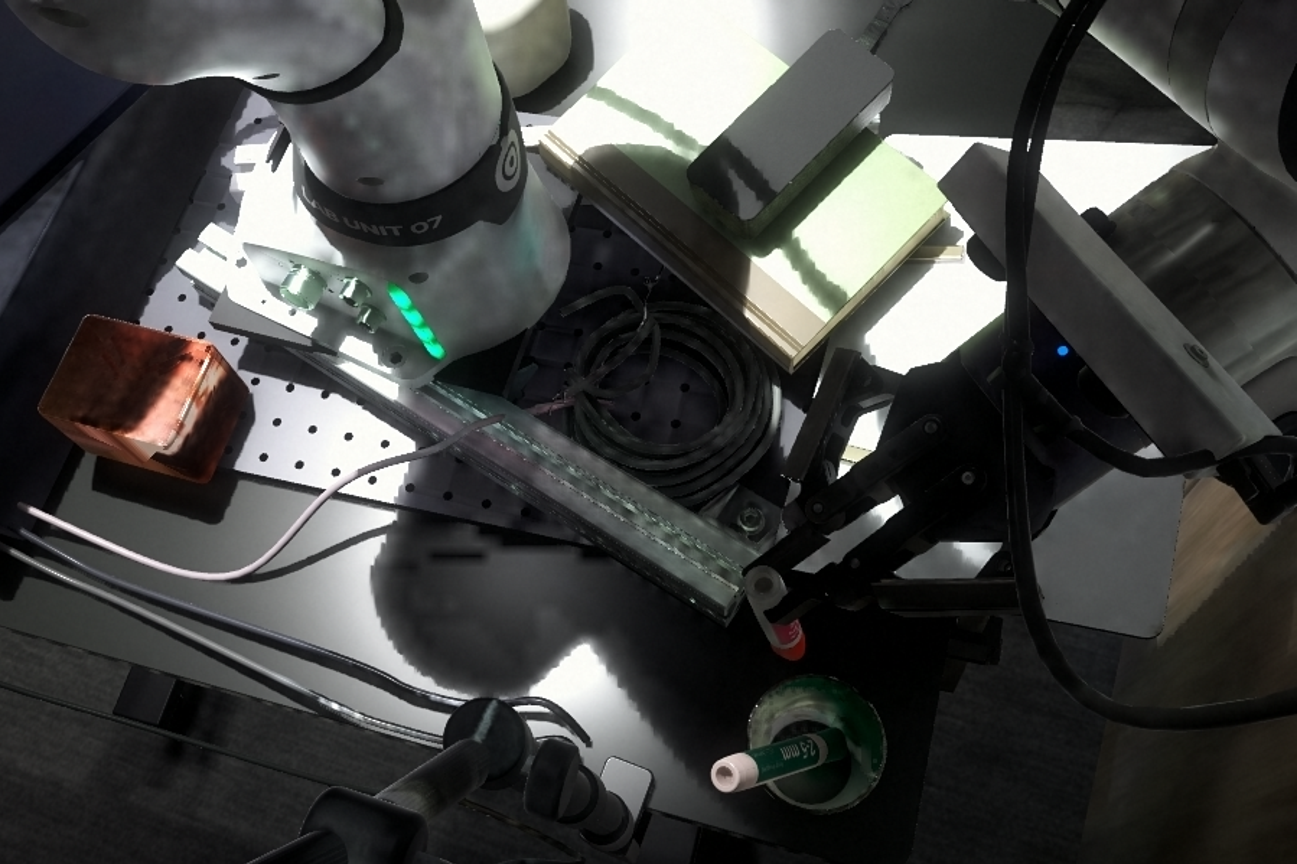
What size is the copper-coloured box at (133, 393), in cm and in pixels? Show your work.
Actual span ≈ 11.1 cm
Edge pixels: (56, 372), (236, 421)
Span in pixels = √((236 − 56)² + (421 − 372)²) = 187 px
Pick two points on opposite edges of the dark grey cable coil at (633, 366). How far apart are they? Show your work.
Actual span ≈ 15.8 cm
Edge pixels: (564, 307), (751, 467)
Span in pixels = √((751 − 564)² + (467 − 307)²) = 246 px
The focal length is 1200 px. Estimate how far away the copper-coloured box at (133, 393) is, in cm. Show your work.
Distance = focal length × actual span ÷ span in pixels = 1200 × 11.1 ÷ 187 = 71.2 cm
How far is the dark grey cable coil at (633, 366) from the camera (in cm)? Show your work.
Distance = focal length × actual span ÷ span in pixels = 1200 × 15.8 ÷ 246 = 77.1 cm
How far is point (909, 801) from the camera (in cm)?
65.1
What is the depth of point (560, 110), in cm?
86.5
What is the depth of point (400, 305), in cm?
67.7
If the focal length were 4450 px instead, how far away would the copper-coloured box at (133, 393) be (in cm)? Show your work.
Distance = focal length × actual span ÷ span in pixels = 4450 × 11.1 ÷ 187 = 264.1 cm
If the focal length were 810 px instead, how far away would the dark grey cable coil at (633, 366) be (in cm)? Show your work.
Distance = focal length × actual span ÷ span in pixels = 810 × 15.8 ÷ 246 = 52.0 cm
